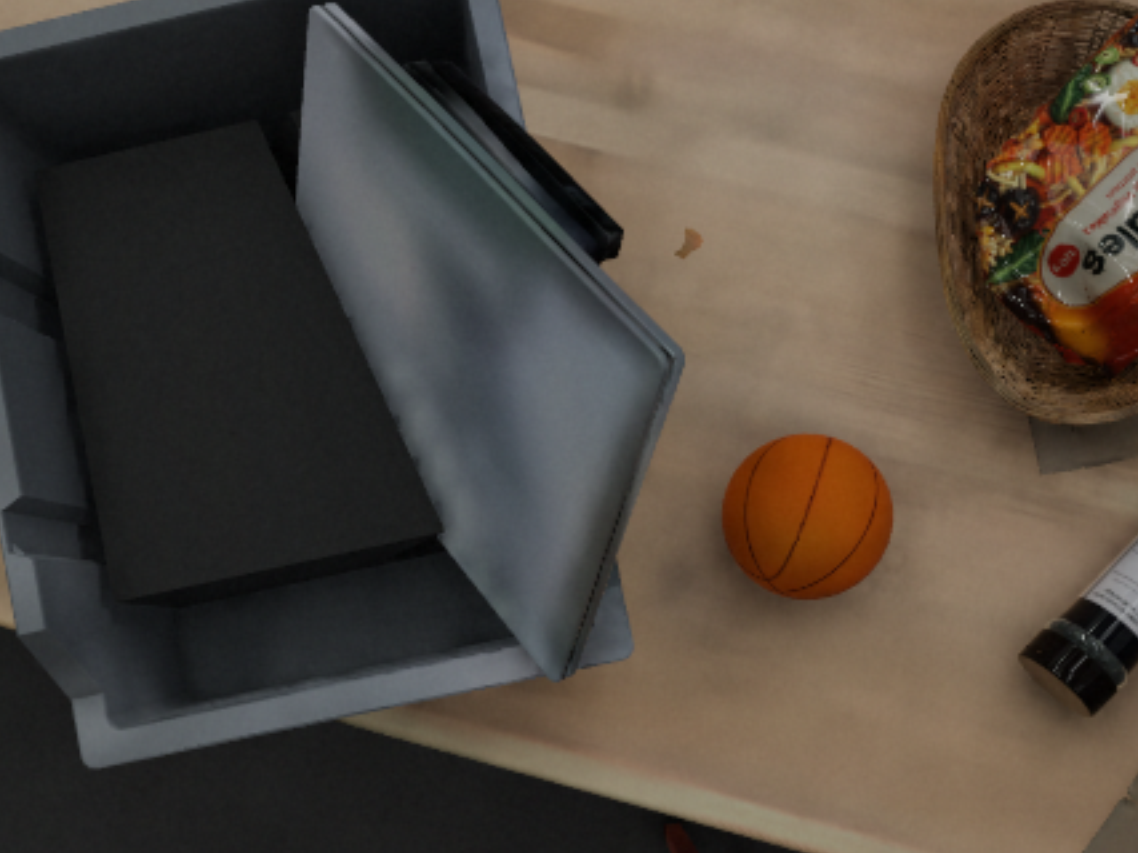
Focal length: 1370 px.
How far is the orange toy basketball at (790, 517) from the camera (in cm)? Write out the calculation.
Real size ≈ 8.7 cm
Endpoints: (722, 517), (892, 517)
Size in the image = 892 - 722 = 170 px
Distance = focal length · real size / size in the image = 1370 · 8.7 / 170 = 70.1 cm
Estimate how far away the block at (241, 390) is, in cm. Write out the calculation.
Real size ≈ 23.3 cm
Endpoints: (186, 136), (283, 585)
Size in the image = √((283 - 186)² + (585 - 136)²) = 459 px
Distance = focal length · real size / size in the image = 1370 · 23.3 / 459 = 69.5 cm
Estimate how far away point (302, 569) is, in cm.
71.2
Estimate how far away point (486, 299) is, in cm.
58.2
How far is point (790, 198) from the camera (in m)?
0.788
